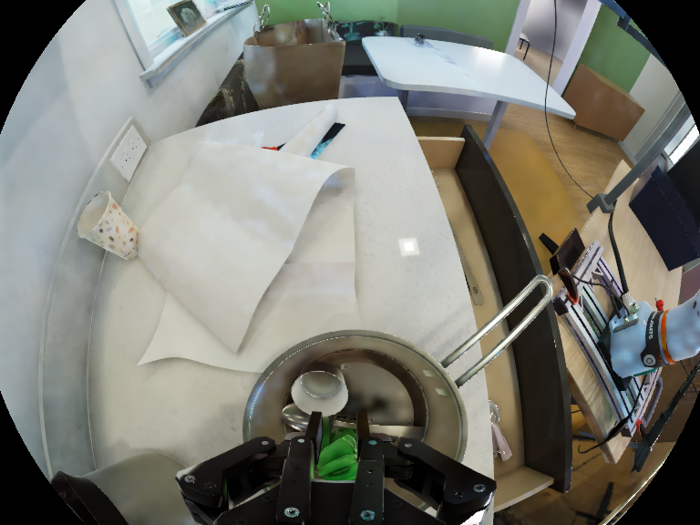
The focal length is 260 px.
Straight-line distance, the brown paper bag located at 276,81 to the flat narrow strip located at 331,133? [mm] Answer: 257 mm
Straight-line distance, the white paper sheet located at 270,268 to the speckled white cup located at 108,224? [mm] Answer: 281 mm
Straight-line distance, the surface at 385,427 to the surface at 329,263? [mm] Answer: 194 mm
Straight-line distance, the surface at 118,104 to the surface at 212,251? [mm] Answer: 522 mm
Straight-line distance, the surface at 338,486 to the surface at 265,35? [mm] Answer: 1140 mm
